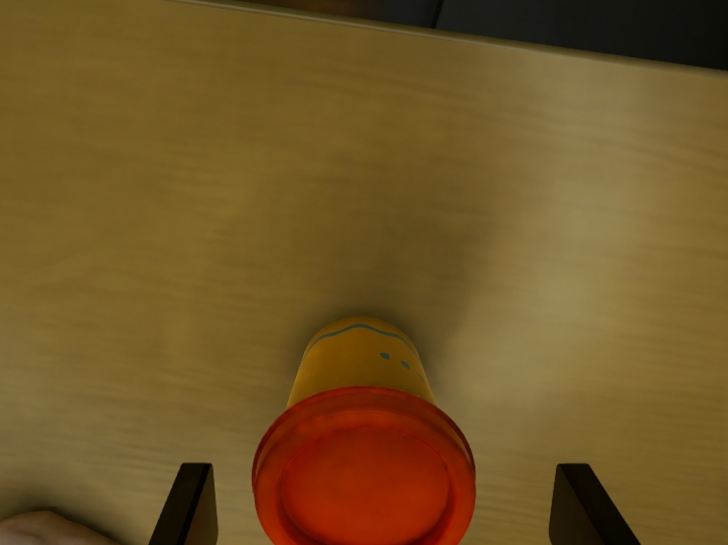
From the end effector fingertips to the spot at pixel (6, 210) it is 126 mm.
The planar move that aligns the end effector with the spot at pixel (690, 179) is 88 mm to the right and 66 mm up.
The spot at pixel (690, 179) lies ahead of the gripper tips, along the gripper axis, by 41 mm.
